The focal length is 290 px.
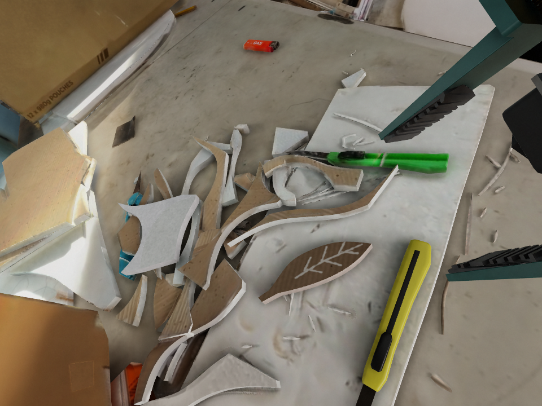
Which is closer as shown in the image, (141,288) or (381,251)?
(381,251)

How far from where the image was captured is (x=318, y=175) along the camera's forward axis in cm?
34.0

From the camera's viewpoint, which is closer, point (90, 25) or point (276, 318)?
point (276, 318)

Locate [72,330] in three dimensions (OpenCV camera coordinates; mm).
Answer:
(-182, 117, 254)

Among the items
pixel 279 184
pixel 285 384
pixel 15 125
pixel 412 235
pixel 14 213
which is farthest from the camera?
pixel 15 125

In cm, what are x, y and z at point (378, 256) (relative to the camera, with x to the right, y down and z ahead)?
(9.6, 4.8, 26.8)

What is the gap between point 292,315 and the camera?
26.7 centimetres

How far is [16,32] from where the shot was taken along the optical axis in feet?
2.17

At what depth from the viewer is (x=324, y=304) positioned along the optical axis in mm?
262

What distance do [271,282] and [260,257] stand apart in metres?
0.03

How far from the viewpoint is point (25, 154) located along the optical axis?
615 mm

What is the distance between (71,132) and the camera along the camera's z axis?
0.63 metres

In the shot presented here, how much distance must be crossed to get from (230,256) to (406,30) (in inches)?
69.12

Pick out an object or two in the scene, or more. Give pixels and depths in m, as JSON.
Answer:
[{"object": "black square scrap", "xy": [122, 133], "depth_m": 0.614}, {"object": "green craft knife", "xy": [419, 159], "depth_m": 0.292}, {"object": "foam scrap", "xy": [263, 197], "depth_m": 0.339}, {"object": "brown carved leaf", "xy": [309, 268], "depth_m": 0.275}]

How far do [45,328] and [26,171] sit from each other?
48.2 centimetres

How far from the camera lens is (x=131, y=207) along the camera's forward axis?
0.41 m

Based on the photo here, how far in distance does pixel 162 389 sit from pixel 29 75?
2.805ft

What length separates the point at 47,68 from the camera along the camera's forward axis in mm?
731
